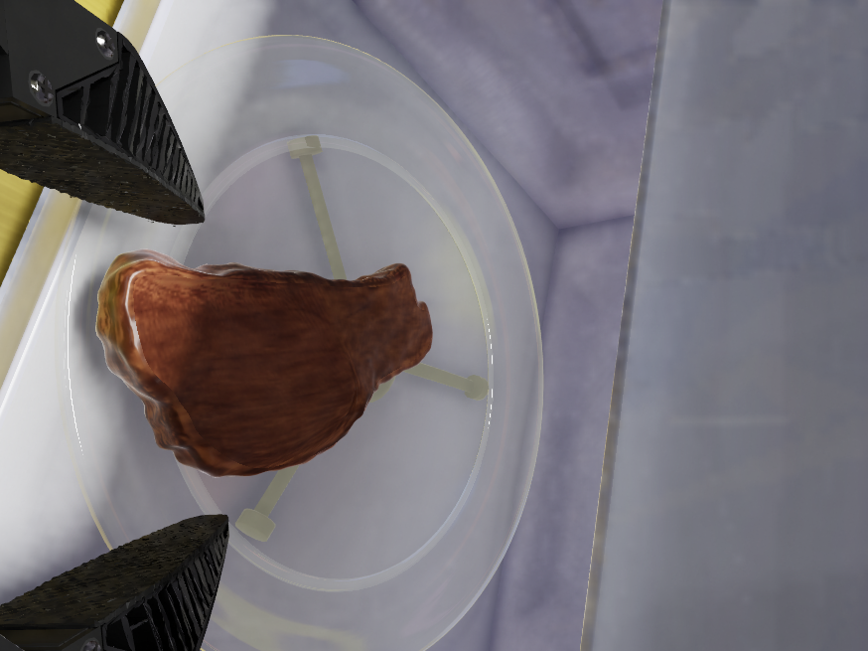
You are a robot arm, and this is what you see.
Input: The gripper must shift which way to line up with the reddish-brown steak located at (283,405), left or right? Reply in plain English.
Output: Relative to the gripper, the reddish-brown steak located at (283,405) is on the right.
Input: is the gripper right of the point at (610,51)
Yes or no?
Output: No.
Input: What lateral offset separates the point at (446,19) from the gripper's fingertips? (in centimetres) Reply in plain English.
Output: The lateral shift required before the jaws line up with the point at (446,19) is 5.4 centimetres to the right.
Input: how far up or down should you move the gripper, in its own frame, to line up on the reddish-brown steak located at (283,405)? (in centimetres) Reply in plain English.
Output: In the end effector's frame, the vertical correction needed to align with the reddish-brown steak located at (283,405) is 1.1 centimetres down.
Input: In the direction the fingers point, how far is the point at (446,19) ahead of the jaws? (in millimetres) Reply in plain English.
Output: In the pointing direction, the distance still to close between the jaws and the point at (446,19) is 103 millimetres.
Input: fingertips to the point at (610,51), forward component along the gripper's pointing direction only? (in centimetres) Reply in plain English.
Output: Counting only the direction the gripper points, the point at (610,51) is ahead of the jaw tips by 12.1 centimetres.
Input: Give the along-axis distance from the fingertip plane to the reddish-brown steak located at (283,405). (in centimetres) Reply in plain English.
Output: Along the tool axis, the reddish-brown steak located at (283,405) sits beyond the tool tip by 1.3 centimetres.
